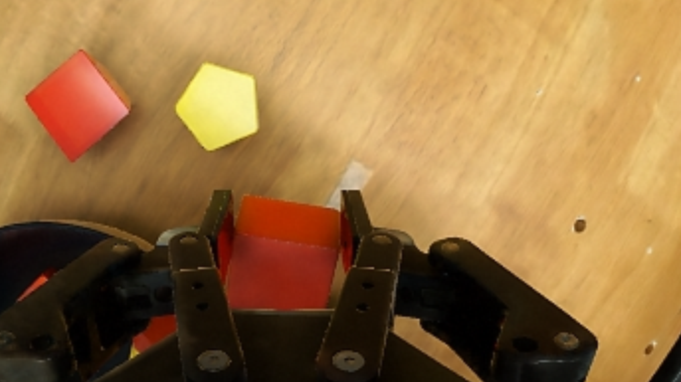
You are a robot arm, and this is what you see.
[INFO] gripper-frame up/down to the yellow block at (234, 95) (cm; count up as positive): +2.9
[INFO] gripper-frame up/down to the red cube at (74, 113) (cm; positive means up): +2.1
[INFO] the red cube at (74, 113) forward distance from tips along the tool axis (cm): 6.3
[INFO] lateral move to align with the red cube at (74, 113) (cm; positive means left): +10.5
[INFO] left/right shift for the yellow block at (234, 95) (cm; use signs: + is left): +2.4
